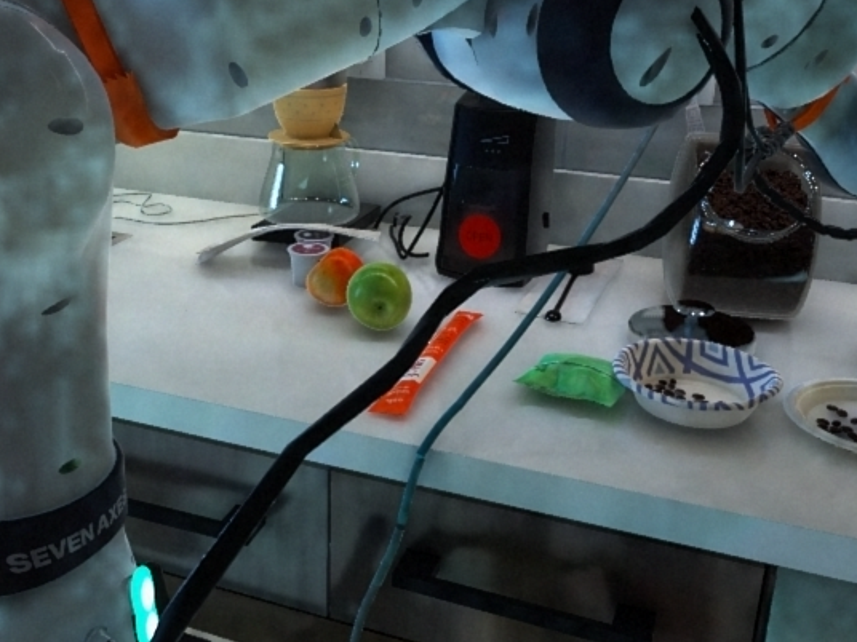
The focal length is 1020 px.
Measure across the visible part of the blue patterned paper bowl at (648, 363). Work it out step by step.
Physical span ~ 13.5 cm
Edge pixels: (614, 369), (771, 396)
Span in the image = sqrt((771 - 614)**2 + (396 - 369)**2) = 159 px
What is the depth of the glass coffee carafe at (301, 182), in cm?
138.3
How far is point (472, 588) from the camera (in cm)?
87.7
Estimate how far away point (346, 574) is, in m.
0.968
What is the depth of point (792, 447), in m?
0.881
